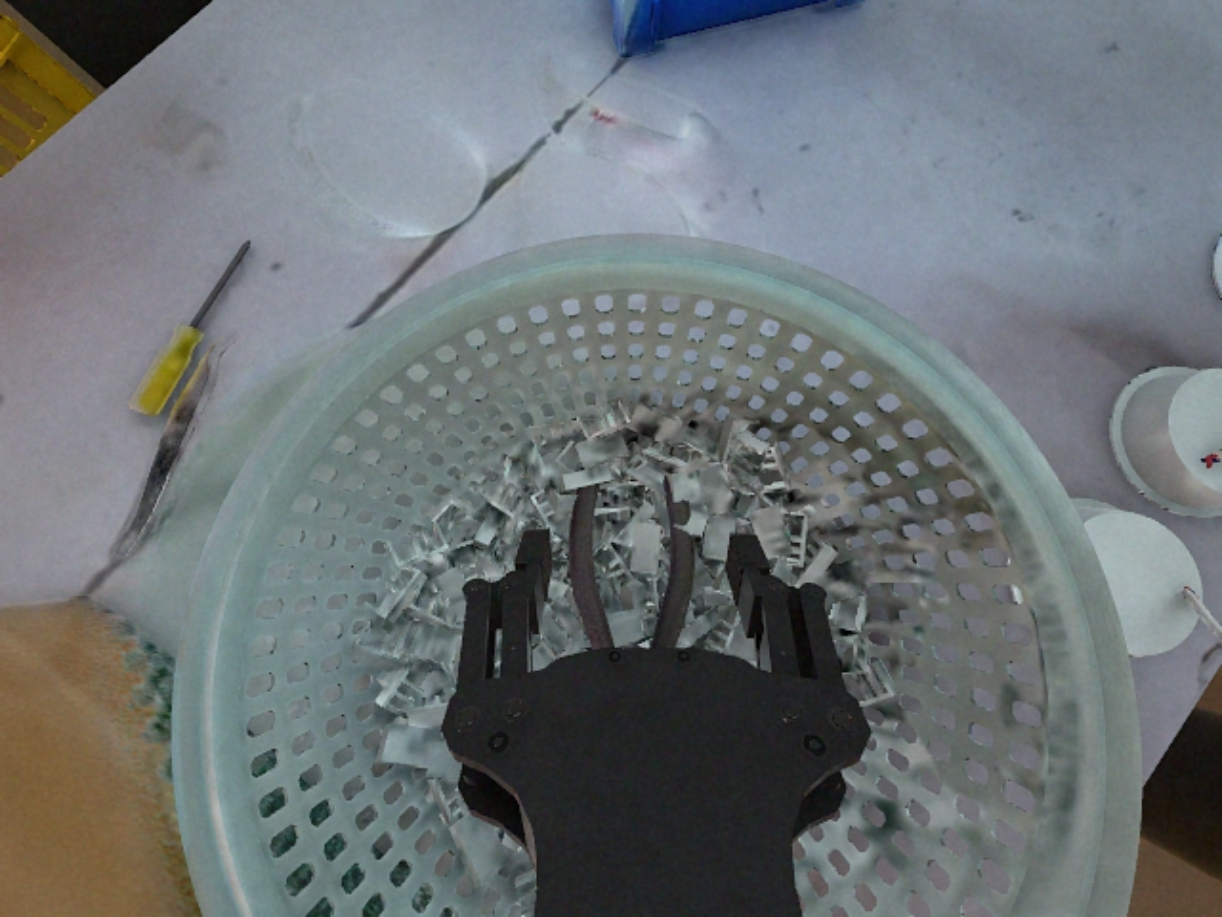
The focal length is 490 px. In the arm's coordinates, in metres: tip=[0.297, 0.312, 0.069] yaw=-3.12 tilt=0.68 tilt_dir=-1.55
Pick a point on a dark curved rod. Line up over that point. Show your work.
Dark curved rod: pixel (587, 579)
Spot straight below the gripper: (634, 543)
Offset right in the image ≈ -0.018 m
Offset up in the image ≈ -0.015 m
Image right, in the arm's axes = (cos(yaw), sin(yaw)) = (cos(-3.12), sin(-3.12)) = (-1.000, -0.022)
Image up, in the arm's axes = (-sin(yaw), cos(yaw)) = (0.022, -1.000)
Move = offset right × image right + offset up × image up = -0.018 × (-1.000, -0.022) + (-0.015) × (0.022, -1.000) = (0.018, 0.015) m
Target = tip + move = (0.297, 0.312) + (0.018, 0.015) = (0.315, 0.327) m
Length of the move = √(0.018² + 0.015²) = 0.023 m
Lined up already (within 0.02 m)? 0.023 ≥ 0.02, so no
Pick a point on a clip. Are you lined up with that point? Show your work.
Clip: pixel (711, 484)
Spot straight below the gripper: (634, 543)
Offset right in the image ≈ 0.032 m
Offset up in the image ≈ 0.024 m
Image right, in the arm's axes = (cos(yaw), sin(yaw)) = (cos(-3.12), sin(-3.12)) = (-1.000, -0.022)
Image up, in the arm's axes = (-sin(yaw), cos(yaw)) = (0.022, -1.000)
Move = offset right × image right + offset up × image up = 0.032 × (-1.000, -0.022) + 0.024 × (0.022, -1.000) = (-0.031, -0.025) m
Target = tip + move = (0.297, 0.312) + (-0.031, -0.025) = (0.266, 0.287) m
Length of the move = √((-0.031)² + (-0.025)²) = 0.040 m
Lined up (within 0.02 m)? 0.040 ≥ 0.02, so no
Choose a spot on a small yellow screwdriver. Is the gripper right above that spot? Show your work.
Small yellow screwdriver: pixel (167, 373)
Spot straight below the gripper: (634, 543)
Offset right in the image ≈ -0.220 m
Offset up in the image ≈ 0.075 m
Image right, in the arm's axes = (cos(yaw), sin(yaw)) = (cos(-3.12), sin(-3.12)) = (-1.000, -0.022)
Image up, in the arm's axes = (-sin(yaw), cos(yaw)) = (0.022, -1.000)
Move = offset right × image right + offset up × image up = -0.220 × (-1.000, -0.022) + 0.075 × (0.022, -1.000) = (0.222, -0.070) m
Target = tip + move = (0.297, 0.312) + (0.222, -0.070) = (0.519, 0.242) m
Length of the move = √(0.222² + (-0.070)²) = 0.233 m
Lined up (within 0.02 m)? 0.233 ≥ 0.02, so no
